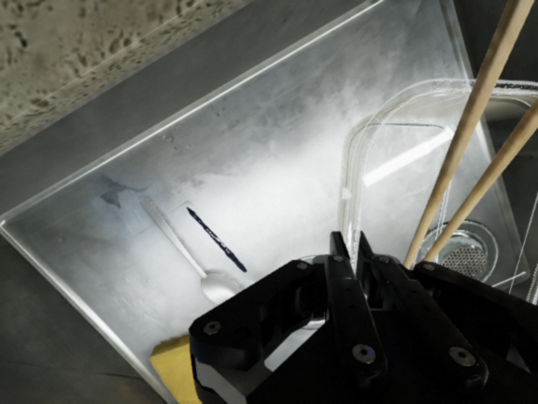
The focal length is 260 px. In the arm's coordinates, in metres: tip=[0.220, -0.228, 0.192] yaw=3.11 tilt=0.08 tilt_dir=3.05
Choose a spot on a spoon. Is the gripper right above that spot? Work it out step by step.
Spoon: at (210, 284)
Spot straight below the gripper: (314, 188)
Offset right in the image ~ -0.131 m
Offset up in the image ~ -0.125 m
Image right, in the arm's axes = (cos(yaw), sin(yaw)) = (cos(3.11), sin(3.11)) = (-1.000, 0.032)
Image up, in the arm's axes = (-sin(yaw), cos(yaw)) = (-0.032, -1.000)
Move = offset right * image right + offset up * image up = -0.131 * (-1.000, 0.032) + (-0.125) * (-0.032, -1.000) = (0.135, 0.121) m
Target = tip + move = (0.220, -0.228) + (0.135, 0.121) = (0.355, -0.107) m
Length of the move = sqrt(0.135**2 + 0.121**2) = 0.181 m
Lined up (within 0.02 m)? 0.181 >= 0.02, so no
